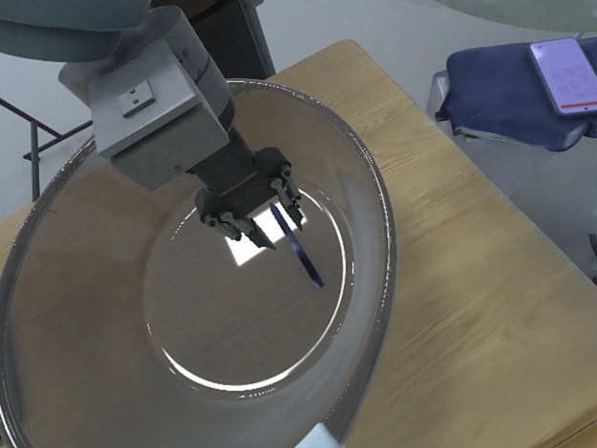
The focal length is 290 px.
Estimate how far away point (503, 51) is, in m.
0.549
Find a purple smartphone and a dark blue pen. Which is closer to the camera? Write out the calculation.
Purple smartphone: at (567, 85), depth ≈ 47.3 cm
Dark blue pen: at (312, 273), depth ≈ 36.1 cm
Depths: 36.1 < 47.3
Closer: dark blue pen
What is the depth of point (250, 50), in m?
0.627
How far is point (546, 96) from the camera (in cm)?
48.1
